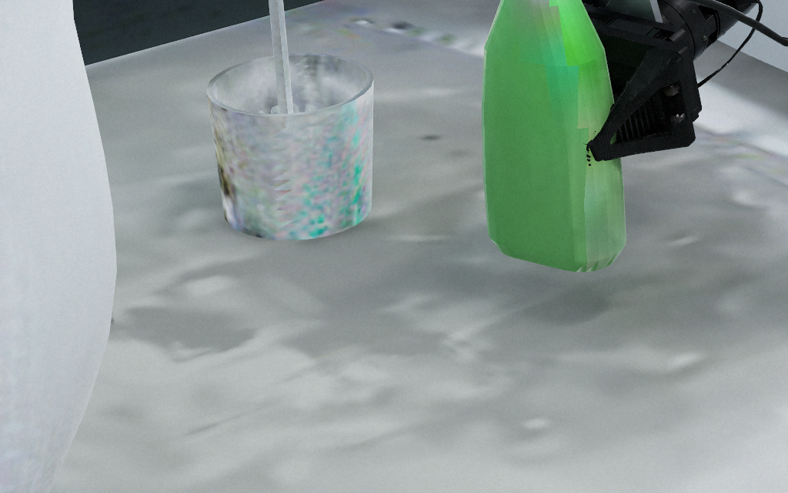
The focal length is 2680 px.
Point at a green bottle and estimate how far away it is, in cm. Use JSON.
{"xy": [544, 221], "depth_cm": 168.7}
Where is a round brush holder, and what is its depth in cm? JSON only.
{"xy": [306, 199], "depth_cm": 183.2}
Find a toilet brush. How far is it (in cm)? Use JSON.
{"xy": [282, 53], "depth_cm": 183.8}
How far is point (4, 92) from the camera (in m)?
1.256
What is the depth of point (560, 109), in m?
1.647
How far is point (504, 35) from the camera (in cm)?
165.3
